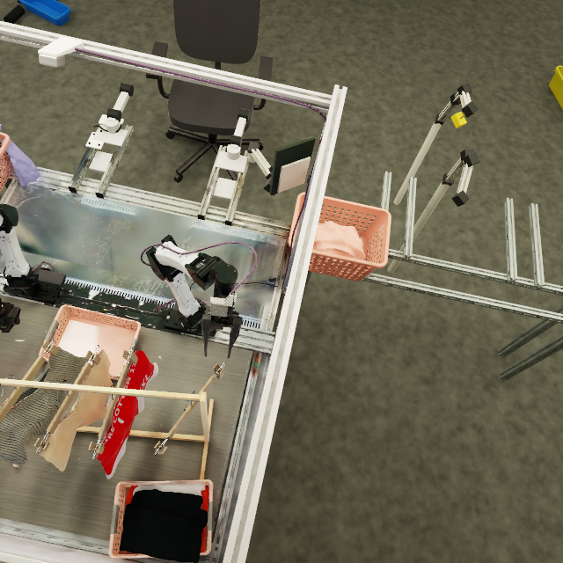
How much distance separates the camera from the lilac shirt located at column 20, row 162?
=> About 2.04 m
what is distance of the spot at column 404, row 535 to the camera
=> About 2.32 m
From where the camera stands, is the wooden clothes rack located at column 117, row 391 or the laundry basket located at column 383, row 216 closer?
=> The wooden clothes rack
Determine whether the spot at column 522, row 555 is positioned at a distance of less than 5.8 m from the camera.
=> Yes
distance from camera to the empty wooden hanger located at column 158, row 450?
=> About 1.22 m
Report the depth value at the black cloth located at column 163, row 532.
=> About 1.48 m
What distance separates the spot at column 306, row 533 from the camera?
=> About 2.28 m
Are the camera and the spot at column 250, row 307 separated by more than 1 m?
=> Yes
